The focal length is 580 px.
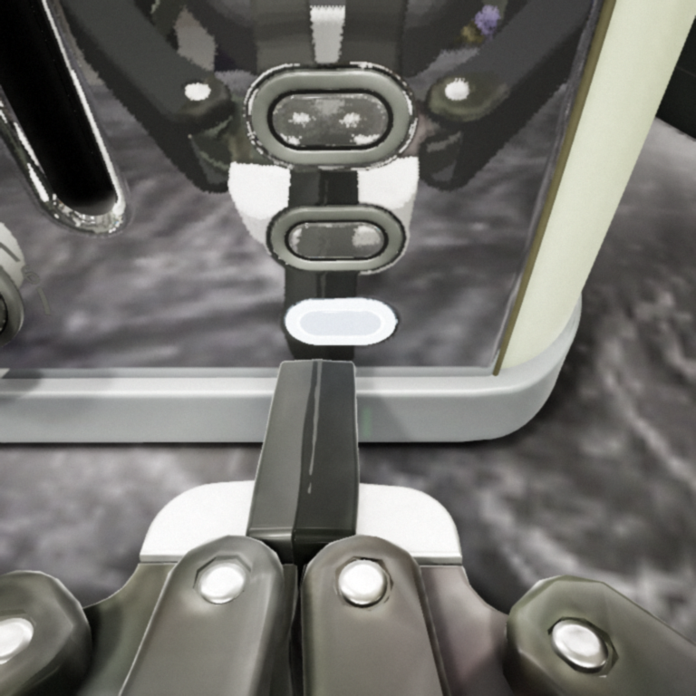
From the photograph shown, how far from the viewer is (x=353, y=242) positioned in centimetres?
7.6

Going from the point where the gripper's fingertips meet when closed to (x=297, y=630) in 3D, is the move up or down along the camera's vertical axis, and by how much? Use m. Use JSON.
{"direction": "down", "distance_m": 0.017}

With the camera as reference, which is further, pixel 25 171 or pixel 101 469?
pixel 101 469

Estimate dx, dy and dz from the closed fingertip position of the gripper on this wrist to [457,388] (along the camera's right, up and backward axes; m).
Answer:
(0.024, 0.003, -0.002)

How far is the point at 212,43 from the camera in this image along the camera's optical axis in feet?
0.187

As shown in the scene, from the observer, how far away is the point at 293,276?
0.082 metres

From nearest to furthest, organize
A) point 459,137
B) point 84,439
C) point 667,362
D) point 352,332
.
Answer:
point 459,137
point 352,332
point 84,439
point 667,362

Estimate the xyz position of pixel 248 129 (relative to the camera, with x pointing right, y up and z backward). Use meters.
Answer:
(-0.011, 0.024, -0.064)

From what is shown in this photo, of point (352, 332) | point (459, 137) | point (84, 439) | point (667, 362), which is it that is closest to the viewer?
point (459, 137)

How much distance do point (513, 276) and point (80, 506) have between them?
0.097 metres

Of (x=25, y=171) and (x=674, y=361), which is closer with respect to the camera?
(x=25, y=171)

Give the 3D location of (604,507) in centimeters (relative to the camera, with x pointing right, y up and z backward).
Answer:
(5.2, -3.2, -11.6)

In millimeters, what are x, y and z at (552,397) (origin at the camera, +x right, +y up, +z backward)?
(46, -11, -131)

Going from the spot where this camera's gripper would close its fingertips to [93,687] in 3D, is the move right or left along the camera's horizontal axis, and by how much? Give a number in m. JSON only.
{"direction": "left", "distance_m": 0.017}

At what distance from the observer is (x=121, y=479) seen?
12.2 cm

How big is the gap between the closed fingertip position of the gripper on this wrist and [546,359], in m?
0.042

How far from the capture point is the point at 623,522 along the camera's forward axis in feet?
0.375

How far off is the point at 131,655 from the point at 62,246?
52mm

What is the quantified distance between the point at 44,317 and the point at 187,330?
0.071ft

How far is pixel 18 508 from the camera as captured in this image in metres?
0.119

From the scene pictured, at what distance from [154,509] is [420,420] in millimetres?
57

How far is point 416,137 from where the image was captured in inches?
2.54

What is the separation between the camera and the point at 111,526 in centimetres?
11.6

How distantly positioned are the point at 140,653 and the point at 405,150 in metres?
0.056

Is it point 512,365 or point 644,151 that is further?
point 644,151

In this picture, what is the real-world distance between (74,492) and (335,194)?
8.9 centimetres

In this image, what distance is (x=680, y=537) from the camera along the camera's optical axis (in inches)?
4.43
